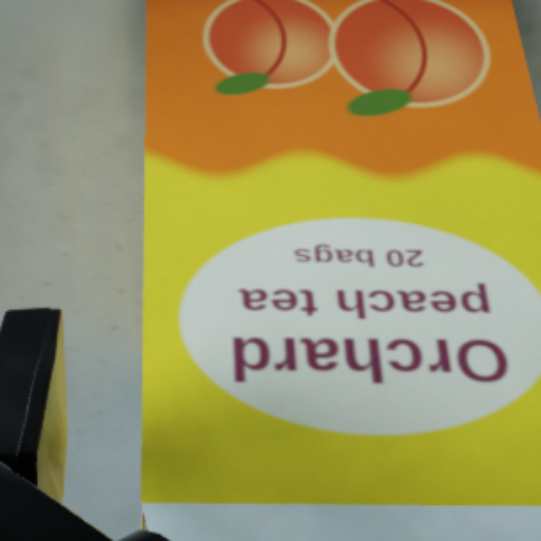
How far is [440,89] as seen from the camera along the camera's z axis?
21.0 cm

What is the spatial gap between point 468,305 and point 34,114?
4.34 inches

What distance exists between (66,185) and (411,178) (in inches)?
3.96

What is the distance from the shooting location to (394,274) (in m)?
0.19

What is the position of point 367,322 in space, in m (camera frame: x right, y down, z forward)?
(0.014, 0.008, 0.181)

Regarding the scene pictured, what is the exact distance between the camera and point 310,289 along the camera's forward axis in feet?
0.60

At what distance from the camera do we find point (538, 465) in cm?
17.0

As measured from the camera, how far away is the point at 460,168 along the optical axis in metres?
0.20

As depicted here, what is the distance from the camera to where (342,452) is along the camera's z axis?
0.17 meters

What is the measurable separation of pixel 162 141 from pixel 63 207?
0.09 meters

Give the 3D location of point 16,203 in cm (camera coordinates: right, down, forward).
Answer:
(-5.8, -1.5, 27.6)

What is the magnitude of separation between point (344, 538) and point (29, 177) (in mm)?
137

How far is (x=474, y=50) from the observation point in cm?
21.7

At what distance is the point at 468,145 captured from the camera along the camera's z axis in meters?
0.20

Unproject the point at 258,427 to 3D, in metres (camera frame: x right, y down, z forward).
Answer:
(-0.002, 0.022, 0.170)

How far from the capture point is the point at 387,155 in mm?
201
